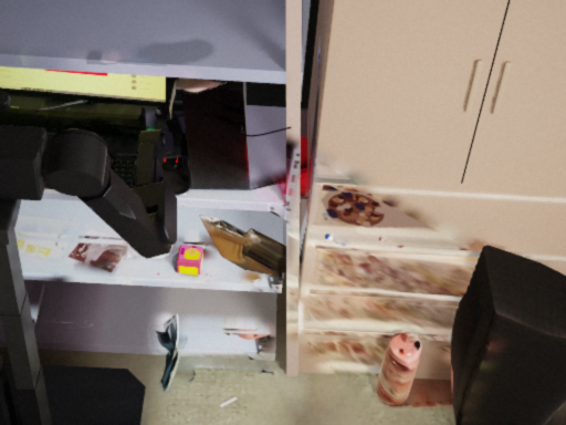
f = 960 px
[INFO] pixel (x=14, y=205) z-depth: 2.08 m
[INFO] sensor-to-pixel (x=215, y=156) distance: 2.64 m
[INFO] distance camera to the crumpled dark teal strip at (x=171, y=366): 3.13 m
